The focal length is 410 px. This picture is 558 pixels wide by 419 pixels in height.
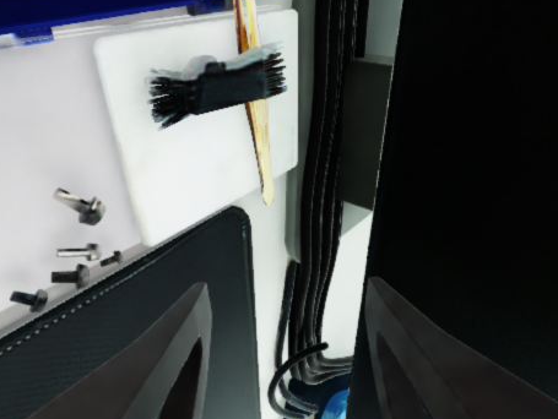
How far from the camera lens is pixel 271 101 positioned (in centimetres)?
16.2

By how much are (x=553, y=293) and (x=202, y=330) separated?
0.314 feet

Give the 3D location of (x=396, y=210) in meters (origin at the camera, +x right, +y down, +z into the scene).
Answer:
(0.035, 0.000, 0.122)

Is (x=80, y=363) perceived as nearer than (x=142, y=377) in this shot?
No

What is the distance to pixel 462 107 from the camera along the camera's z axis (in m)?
0.100

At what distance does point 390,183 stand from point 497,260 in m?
0.037

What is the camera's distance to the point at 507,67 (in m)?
0.092

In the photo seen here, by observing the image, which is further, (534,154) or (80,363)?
(80,363)

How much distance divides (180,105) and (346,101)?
0.095 metres

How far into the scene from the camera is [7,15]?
0.090 metres

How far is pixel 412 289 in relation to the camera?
0.436ft

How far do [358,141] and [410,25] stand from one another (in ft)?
0.317

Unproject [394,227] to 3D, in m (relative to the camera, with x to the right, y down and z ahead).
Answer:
(0.036, 0.006, 0.125)

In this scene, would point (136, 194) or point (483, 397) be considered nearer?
point (483, 397)

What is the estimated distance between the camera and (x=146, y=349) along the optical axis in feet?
0.253

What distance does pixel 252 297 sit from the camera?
204mm

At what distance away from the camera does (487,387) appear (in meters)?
0.062

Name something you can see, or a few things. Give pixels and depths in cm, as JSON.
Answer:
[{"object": "small black brush", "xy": [194, 86], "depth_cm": 11.4}, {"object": "black cable", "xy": [290, 262], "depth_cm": 22.4}, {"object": "small screw", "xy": [91, 208], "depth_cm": 11.2}, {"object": "gold tweezers", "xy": [258, 129], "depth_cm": 15.2}]
